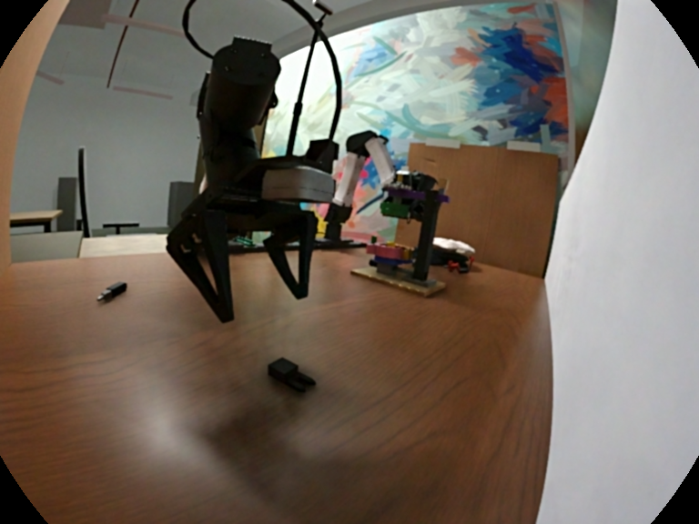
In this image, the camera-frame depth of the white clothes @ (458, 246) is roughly 38 inches.
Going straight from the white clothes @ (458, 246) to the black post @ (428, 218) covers 17 inches.
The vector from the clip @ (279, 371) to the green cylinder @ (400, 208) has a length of 19 inches.
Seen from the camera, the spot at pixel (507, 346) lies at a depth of 14 inches.
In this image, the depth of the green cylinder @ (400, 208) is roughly 24 inches.
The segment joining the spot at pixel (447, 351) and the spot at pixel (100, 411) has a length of 15 inches.
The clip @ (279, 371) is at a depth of 9 inches.
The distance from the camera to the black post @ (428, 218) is 23 inches.
